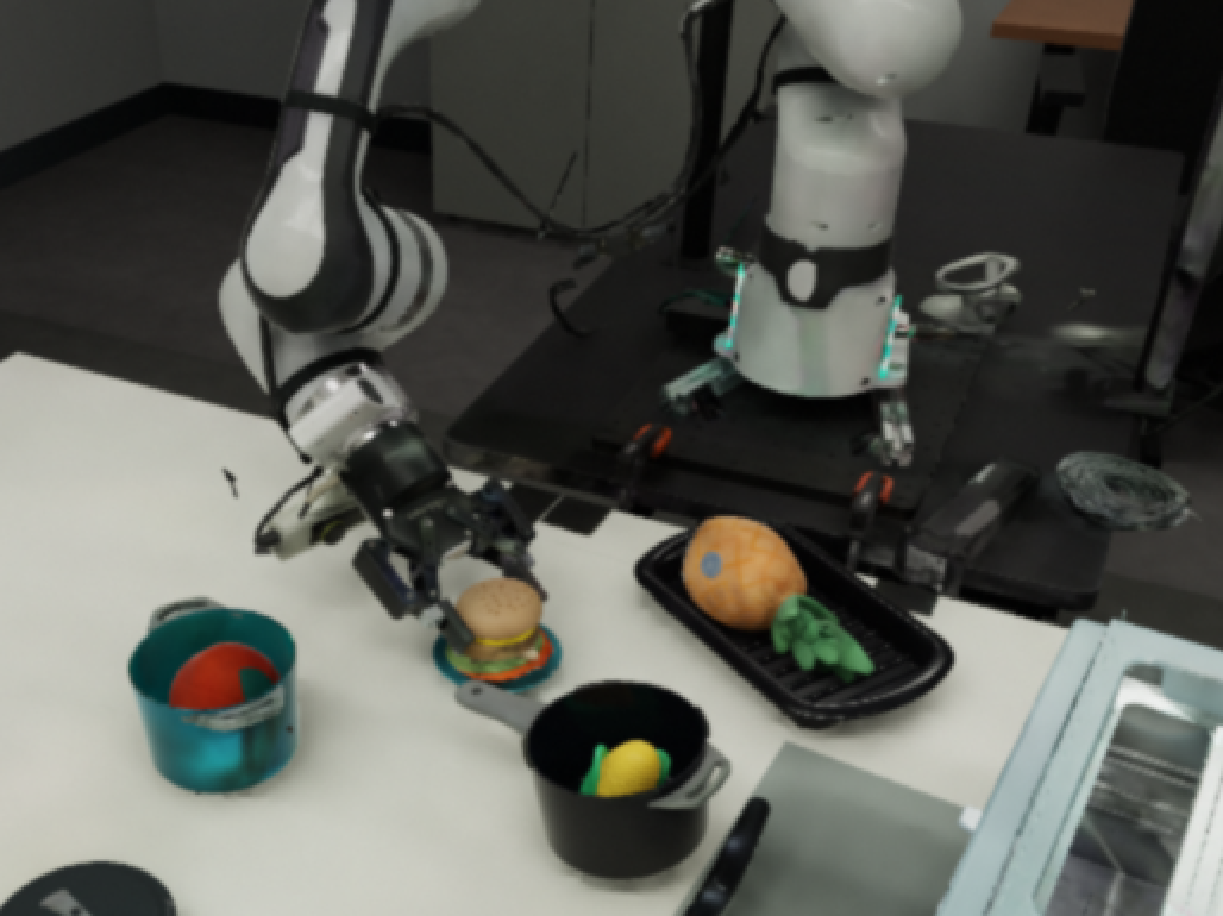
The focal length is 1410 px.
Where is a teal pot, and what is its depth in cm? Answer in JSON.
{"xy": [210, 736], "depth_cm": 93.8}
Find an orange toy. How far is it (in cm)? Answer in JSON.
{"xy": [762, 579], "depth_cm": 106.8}
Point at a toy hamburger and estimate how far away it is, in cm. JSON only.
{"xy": [491, 610], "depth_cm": 103.2}
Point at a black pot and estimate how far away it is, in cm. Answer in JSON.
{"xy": [610, 714], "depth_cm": 95.0}
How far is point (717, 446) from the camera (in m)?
1.33
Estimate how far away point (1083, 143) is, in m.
2.06
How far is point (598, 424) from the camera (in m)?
1.39
